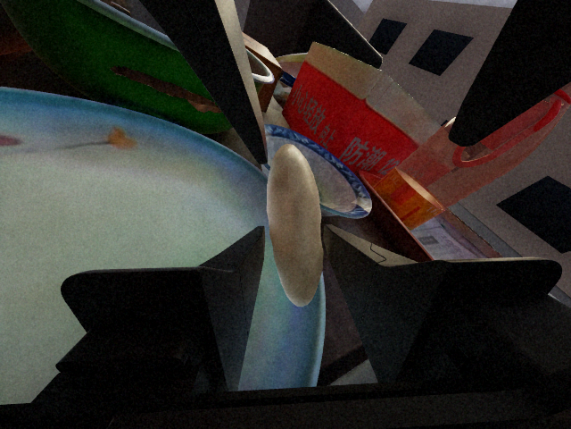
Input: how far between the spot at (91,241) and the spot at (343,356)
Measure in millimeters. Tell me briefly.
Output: It's about 188 millimetres.
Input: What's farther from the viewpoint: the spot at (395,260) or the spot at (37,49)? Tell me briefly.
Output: Looks like the spot at (37,49).
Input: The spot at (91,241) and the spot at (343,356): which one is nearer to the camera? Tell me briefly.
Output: The spot at (91,241) is closer to the camera.
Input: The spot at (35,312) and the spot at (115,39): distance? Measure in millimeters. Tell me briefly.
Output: That's roughly 179 millimetres.
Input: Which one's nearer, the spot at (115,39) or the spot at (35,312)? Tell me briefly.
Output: The spot at (35,312) is the nearer one.
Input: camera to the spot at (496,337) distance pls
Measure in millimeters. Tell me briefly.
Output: Somewhere near 32 millimetres.
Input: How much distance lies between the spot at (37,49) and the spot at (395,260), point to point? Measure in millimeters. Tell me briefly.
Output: Roughly 300 millimetres in a straight line.
